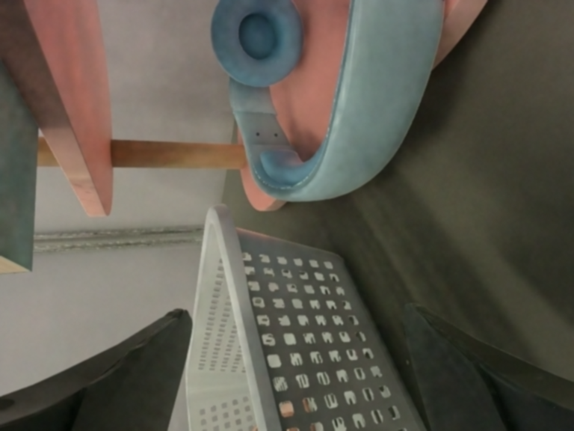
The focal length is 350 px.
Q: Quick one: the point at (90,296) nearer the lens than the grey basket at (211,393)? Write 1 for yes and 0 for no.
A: 0
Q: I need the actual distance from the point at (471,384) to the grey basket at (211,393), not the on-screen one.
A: 43.3 centimeters.
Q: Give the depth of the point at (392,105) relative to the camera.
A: 14.9 centimeters.
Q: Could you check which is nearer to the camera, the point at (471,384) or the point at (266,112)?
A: The point at (471,384).
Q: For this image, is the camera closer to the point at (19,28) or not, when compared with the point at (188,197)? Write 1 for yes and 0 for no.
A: 1
